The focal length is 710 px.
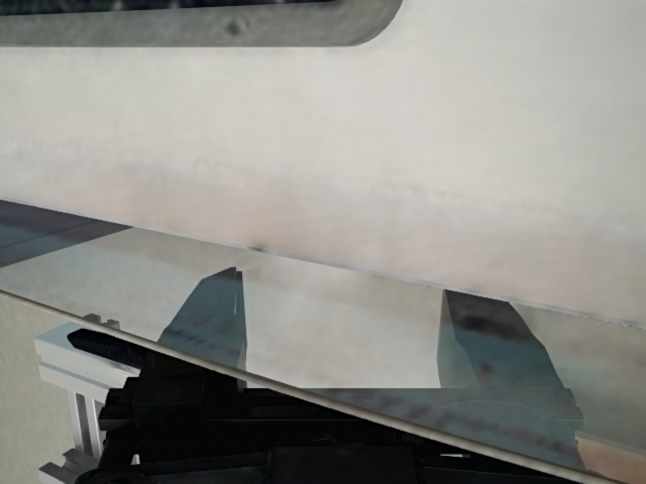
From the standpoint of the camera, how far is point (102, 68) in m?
0.174

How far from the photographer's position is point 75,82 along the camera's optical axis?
7.13 inches

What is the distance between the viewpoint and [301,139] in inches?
5.79

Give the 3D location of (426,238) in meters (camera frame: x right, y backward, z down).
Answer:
(0.020, -0.137, -0.001)

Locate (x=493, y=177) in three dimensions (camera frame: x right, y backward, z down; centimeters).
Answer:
(3.0, -12.6, -1.1)

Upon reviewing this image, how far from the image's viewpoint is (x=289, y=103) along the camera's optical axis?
0.480 feet

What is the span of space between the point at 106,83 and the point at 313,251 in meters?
0.069

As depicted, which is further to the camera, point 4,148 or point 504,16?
point 4,148

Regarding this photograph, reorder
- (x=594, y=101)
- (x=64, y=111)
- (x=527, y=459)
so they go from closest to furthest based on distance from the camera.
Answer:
(x=527, y=459), (x=594, y=101), (x=64, y=111)

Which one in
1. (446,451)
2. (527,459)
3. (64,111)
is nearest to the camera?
(527,459)

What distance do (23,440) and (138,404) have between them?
1714 mm

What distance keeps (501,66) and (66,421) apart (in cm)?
158.5

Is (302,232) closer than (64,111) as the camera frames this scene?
Yes

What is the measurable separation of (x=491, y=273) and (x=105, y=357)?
0.186m

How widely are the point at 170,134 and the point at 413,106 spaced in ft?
0.211

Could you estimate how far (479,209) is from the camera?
12.9 centimetres

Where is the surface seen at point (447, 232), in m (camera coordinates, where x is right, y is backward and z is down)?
(0.024, -0.134, -0.002)

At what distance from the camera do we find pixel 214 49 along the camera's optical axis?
0.153 meters

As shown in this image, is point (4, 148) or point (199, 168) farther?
point (4, 148)

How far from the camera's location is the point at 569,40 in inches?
4.44

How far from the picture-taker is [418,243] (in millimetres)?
138

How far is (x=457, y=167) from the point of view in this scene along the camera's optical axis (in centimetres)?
13.0

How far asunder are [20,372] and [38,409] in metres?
0.093
